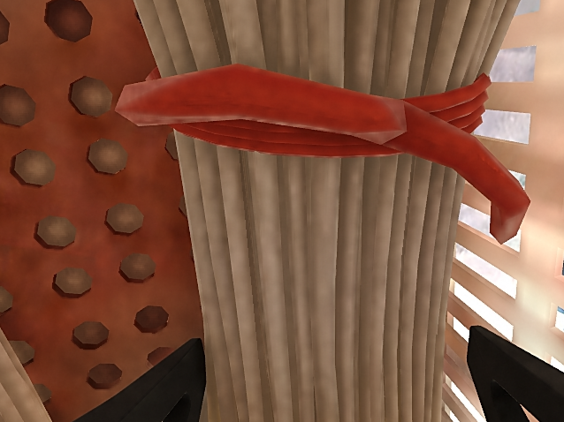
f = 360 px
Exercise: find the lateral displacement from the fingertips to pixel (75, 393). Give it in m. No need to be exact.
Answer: Just about 0.10 metres to the left.
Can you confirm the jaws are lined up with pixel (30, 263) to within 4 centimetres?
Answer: no
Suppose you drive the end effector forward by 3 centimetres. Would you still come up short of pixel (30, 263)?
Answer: no
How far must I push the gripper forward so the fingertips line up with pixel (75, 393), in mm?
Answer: Approx. 13 millimetres.
